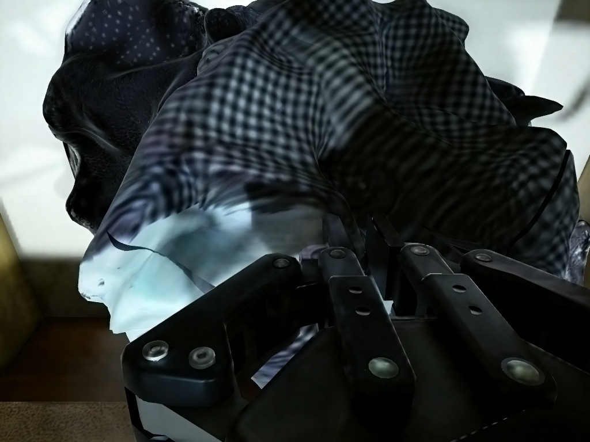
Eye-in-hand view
Is the spot at 219,46 out past 4 inches from the camera? Answer yes or no.
=> Yes
What depth does the camera see the spot at 217,197 at? A rough figure will do.
=> Approx. 7 inches
Checking: how far is the spot at 122,281 from the spot at 70,351? A rough figure will do.
=> Approx. 13 inches
How far back from the lens is the spot at 97,336? A rough figure will do.
=> Approx. 18 inches
If I'm looking through this camera, how far away is the spot at 362,38? A rough figure will do.
=> Approx. 8 inches
How far do you reckon the spot at 97,336 is from the spot at 535,198? A rough figure will do.
=> Approx. 18 inches
Looking at this photo, is the spot at 535,198 farther from the camera than the spot at 70,351? Answer yes or no.
=> No
